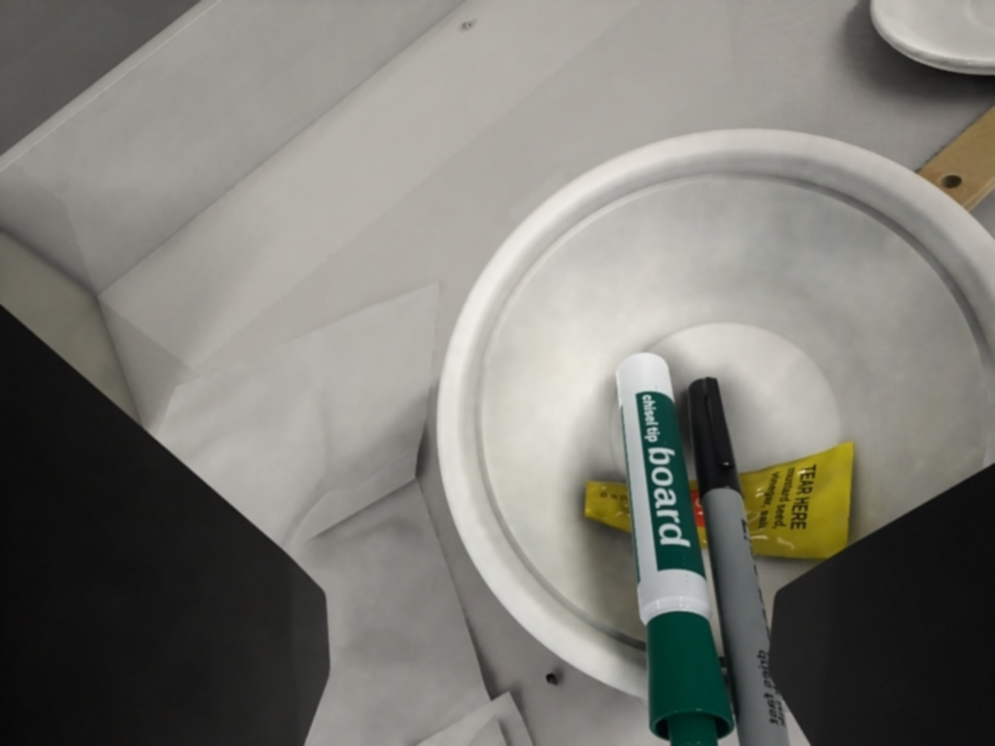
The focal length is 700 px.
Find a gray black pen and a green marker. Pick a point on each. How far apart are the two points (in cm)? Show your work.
Gray black pen: at (723, 528), depth ≈ 18.2 cm
Green marker: at (651, 513), depth ≈ 18.4 cm
Difference in the image plane ≈ 1.9 cm
Depth difference = 18.4 − 18.2 = 0.2 cm
Distance = √(difference in the image plane² + depth difference²) = √(1.9² + 0.2²) = 1.9 cm
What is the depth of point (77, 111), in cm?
44.6
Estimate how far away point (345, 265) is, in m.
0.425
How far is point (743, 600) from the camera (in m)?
0.166
